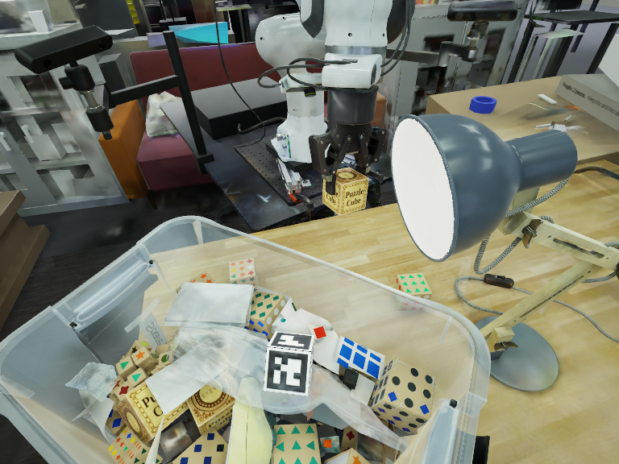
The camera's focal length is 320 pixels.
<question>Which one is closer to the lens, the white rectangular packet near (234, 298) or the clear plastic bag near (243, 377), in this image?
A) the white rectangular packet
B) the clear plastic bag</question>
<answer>B)</answer>
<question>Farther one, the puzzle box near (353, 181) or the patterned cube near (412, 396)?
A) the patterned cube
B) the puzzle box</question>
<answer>B)</answer>
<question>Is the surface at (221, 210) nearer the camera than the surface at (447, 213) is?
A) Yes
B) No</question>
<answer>B)</answer>
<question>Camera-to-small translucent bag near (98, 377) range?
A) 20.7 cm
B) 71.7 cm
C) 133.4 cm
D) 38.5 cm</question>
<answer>D)</answer>
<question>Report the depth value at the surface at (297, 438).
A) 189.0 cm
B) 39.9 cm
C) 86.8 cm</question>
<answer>B)</answer>
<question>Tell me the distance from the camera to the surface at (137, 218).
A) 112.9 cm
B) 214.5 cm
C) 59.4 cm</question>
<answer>B)</answer>
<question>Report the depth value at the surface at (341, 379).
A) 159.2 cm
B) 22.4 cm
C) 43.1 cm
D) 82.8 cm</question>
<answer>C)</answer>
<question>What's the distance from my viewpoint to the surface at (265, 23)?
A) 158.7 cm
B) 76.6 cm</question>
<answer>B)</answer>
